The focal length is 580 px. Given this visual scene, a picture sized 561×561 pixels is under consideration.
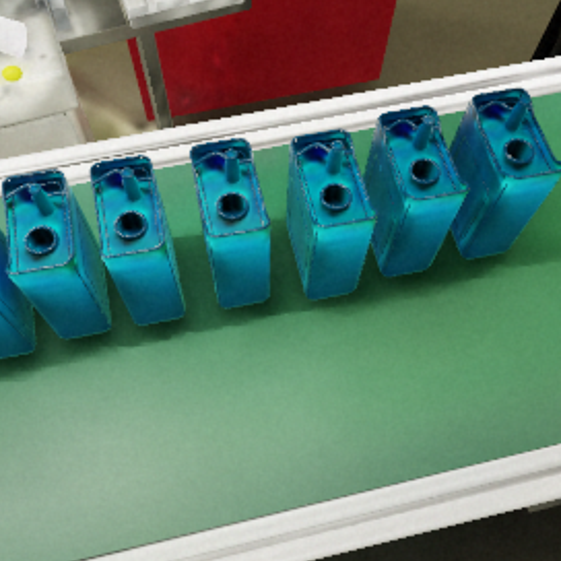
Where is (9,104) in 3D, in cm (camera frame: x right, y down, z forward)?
(-27.7, -17.3, 62.0)

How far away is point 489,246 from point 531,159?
91 mm

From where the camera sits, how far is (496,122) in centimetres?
50.5

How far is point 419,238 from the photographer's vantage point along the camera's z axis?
0.498 m

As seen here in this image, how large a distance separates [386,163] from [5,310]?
323 mm

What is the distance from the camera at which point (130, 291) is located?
18.31 inches

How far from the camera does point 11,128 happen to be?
648 millimetres

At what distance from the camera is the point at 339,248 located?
1.527ft

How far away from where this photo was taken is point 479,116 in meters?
0.508

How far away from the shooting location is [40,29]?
639 millimetres

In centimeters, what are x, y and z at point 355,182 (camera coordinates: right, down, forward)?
(5.8, -7.1, 47.2)

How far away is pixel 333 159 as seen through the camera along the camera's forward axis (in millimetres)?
464

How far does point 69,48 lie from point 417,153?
0.420 metres

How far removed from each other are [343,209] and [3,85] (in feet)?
1.241

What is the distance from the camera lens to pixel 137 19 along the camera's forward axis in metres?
0.624

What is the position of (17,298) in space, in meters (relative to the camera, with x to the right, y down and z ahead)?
(-0.222, 0.018, 0.488)
